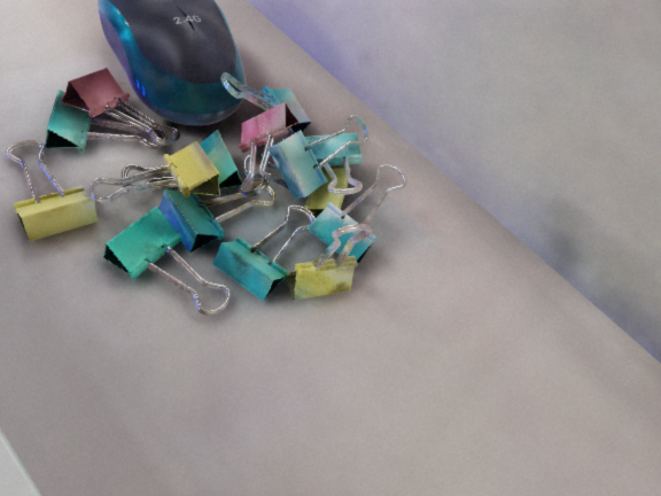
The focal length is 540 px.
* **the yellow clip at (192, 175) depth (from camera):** 21.9 centimetres
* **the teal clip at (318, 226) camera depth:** 22.8 centimetres
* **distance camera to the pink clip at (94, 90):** 23.5 centimetres
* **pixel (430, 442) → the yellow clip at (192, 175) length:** 13.8 centimetres
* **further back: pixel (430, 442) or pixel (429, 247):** pixel (429, 247)
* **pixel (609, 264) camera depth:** 24.4 centimetres
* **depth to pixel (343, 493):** 17.8 centimetres
